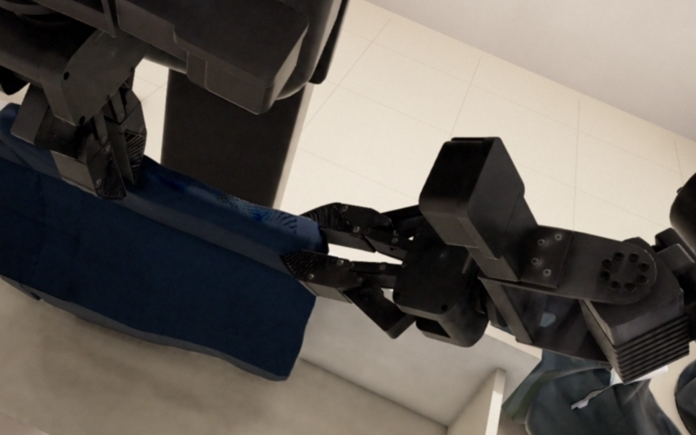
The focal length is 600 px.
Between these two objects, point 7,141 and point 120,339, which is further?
point 120,339

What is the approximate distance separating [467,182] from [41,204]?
0.42m

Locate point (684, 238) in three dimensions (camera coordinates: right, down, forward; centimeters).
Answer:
(20.1, 1.3, 35.5)

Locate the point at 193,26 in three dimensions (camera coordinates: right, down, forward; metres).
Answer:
(-0.066, -0.082, 0.262)

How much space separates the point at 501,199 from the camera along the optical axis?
297 mm

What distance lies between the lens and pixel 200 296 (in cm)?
54.8

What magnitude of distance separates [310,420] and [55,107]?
43.4cm

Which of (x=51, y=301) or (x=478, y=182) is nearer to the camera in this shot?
(x=478, y=182)

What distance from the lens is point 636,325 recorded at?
0.999 ft

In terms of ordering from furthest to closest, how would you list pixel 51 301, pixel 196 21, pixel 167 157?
pixel 167 157 → pixel 51 301 → pixel 196 21

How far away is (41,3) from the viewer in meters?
0.28

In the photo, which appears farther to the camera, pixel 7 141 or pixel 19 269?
pixel 19 269

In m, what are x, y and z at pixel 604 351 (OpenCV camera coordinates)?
(0.159, 0.083, 0.368)

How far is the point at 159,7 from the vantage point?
261 millimetres

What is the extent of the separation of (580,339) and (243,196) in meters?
0.47

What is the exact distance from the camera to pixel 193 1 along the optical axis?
268mm

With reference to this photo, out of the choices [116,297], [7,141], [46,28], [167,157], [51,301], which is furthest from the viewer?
[167,157]

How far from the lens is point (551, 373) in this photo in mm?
1500

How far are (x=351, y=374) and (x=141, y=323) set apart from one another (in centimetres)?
23.6

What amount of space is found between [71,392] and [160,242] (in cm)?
19.4

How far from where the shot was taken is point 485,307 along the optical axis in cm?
38.3

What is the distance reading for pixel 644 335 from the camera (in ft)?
1.04

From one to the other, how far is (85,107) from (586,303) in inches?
11.44
